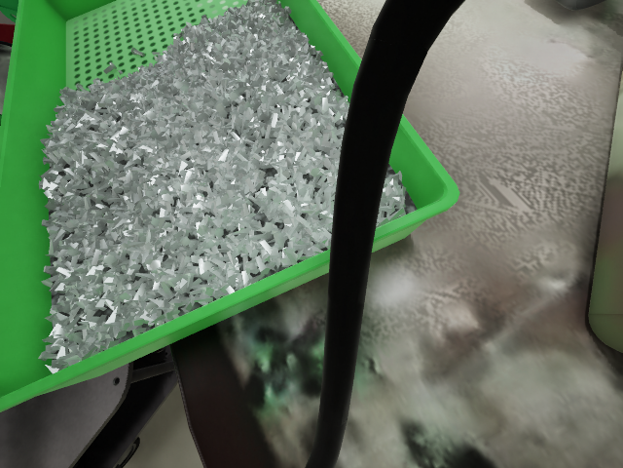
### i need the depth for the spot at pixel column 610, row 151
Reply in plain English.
Estimated at 93mm.

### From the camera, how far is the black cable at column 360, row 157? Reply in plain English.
30mm from the camera.

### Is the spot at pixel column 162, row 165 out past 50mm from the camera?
yes

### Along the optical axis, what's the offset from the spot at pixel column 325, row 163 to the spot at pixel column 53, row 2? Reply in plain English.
The spot at pixel column 53, row 2 is 74mm farther back.

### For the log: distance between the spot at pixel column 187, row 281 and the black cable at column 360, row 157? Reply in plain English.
Around 77mm, point to point.

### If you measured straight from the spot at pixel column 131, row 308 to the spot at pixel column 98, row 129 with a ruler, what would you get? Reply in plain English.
It's about 88mm.

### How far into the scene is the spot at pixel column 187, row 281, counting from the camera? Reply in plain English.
Maybe 82mm.

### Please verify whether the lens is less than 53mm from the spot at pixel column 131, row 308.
no

